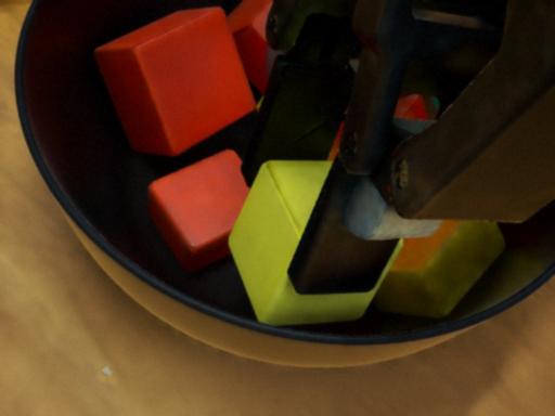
For my lab report, what is the width of the red cube seen at (197, 89)? A rough figure will do.
Approximately 2 inches.
